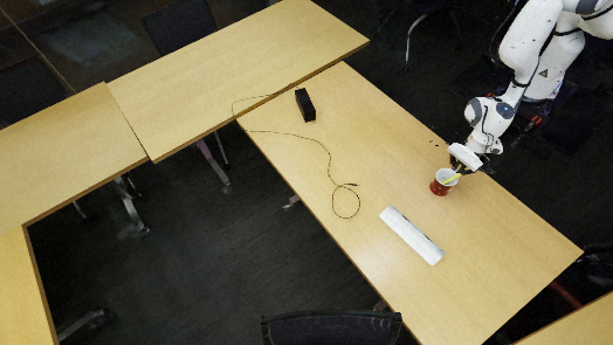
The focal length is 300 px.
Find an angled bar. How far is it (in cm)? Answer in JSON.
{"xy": [393, 221], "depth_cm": 129.0}
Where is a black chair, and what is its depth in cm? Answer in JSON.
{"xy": [172, 29], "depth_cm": 195.0}
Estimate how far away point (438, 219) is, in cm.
128.9
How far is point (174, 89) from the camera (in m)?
1.791
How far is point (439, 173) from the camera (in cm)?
131.6
